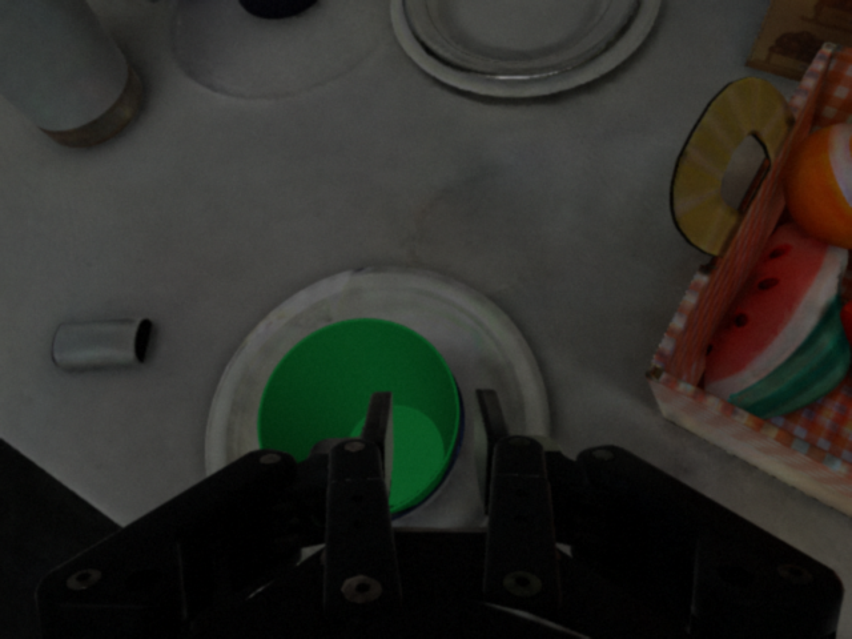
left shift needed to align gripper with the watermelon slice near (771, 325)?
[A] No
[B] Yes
A
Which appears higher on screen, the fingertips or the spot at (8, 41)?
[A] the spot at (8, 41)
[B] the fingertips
A
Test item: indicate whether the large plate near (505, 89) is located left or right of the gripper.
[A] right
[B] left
A
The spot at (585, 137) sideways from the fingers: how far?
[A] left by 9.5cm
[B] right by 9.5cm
B
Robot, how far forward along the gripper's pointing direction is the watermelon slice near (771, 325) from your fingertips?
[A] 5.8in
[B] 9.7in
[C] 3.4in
C
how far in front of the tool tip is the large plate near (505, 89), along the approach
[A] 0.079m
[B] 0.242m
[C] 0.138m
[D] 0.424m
B
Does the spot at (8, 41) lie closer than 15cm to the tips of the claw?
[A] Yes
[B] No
B
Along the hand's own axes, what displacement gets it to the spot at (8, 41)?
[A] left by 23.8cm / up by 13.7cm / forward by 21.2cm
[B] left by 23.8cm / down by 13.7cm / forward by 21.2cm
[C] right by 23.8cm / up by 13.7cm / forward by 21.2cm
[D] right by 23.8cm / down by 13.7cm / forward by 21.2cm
A
